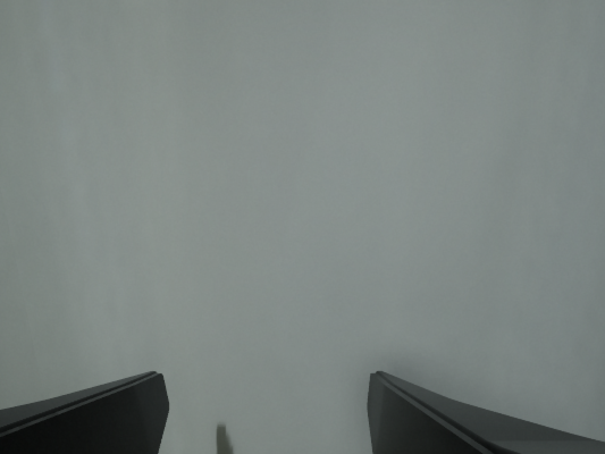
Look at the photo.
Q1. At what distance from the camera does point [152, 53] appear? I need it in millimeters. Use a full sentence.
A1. The depth of point [152, 53] is 122 mm.

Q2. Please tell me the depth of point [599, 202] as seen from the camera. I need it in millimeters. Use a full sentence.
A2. In this image, the depth of point [599, 202] is roughly 80 mm.

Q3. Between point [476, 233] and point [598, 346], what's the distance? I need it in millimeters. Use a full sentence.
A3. The estimated distance from point [598, 346] to point [476, 233] is 29 mm.

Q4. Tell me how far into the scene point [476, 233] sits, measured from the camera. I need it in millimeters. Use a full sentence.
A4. The distance from the camera to point [476, 233] is 89 mm.

